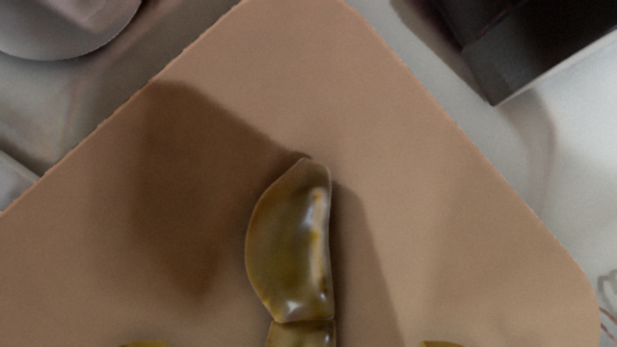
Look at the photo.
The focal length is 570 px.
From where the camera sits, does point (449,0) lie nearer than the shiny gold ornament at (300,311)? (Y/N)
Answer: N
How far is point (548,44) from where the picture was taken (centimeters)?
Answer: 11.5 cm
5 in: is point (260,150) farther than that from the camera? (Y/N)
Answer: N
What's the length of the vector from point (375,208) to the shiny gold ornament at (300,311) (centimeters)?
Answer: 2.3 cm
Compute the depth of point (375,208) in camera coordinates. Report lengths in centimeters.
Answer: 10.4 cm
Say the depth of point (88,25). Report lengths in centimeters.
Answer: 12.9 cm
